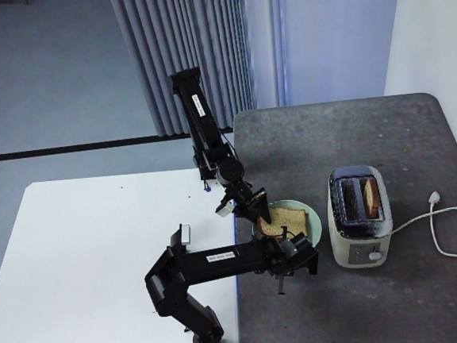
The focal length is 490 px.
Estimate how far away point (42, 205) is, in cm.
165.3
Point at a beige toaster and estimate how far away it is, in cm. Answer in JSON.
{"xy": [355, 230], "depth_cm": 129.2}
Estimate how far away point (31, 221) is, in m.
1.611
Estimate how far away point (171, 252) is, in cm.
98.3
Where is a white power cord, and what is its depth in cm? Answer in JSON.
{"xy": [434, 198], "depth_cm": 151.6}
